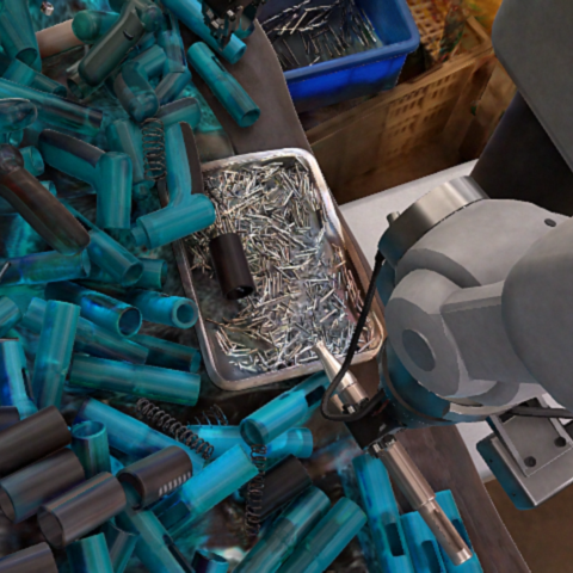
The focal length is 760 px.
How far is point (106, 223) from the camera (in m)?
0.76
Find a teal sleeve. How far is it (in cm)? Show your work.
Position in the image: (143, 386)
Edge pixels: (71, 369), (199, 390)
Size in the image = √((199 − 71)² + (390 − 369)²) = 130 px
Real size ≈ 11.6 cm
Depth = focal length × real size ÷ size in the image = 760 × 11.6 ÷ 130 = 67.8 cm
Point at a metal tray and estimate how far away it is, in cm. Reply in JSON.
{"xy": [352, 259], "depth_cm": 77.6}
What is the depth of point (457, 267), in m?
0.33
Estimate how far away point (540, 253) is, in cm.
25.8
